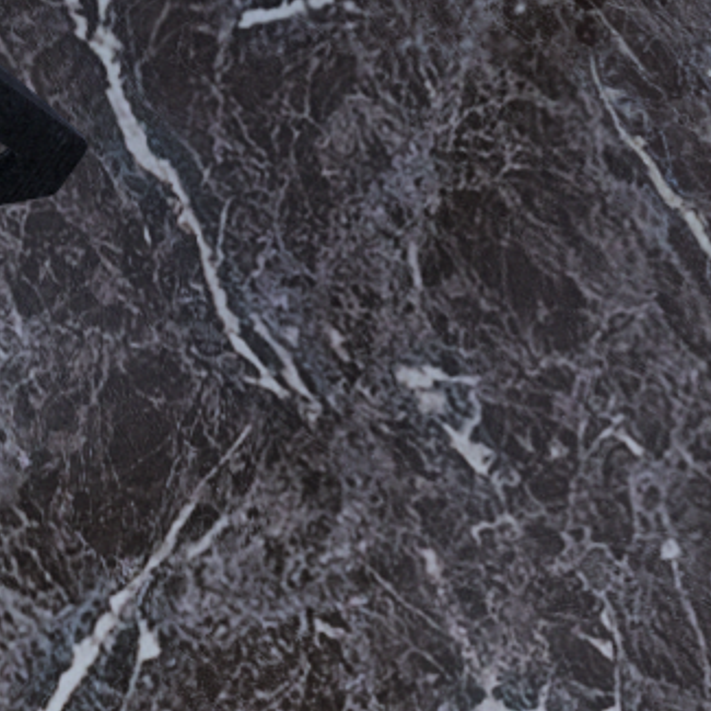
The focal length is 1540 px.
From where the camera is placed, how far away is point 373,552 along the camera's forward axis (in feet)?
1.584

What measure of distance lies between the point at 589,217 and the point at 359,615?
0.170 metres

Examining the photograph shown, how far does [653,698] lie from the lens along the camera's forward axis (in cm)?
48.4

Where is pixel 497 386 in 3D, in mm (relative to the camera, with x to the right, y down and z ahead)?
(47, 10, 515)

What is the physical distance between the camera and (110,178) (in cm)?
51.5

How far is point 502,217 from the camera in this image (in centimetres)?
54.2

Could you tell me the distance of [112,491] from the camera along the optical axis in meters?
0.472

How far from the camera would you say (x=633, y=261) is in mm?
546

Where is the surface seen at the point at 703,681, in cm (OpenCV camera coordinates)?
(10.9, 10.2, 49.0)

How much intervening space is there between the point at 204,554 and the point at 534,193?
0.179 m

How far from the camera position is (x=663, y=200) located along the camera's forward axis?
0.559m

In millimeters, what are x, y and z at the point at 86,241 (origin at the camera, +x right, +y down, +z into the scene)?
(-89, -38, 503)

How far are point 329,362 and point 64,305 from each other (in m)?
0.088

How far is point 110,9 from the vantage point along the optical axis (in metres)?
0.541

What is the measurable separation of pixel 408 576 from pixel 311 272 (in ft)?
0.353

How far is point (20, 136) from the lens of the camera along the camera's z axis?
287 mm

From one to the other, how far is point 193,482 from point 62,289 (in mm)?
77
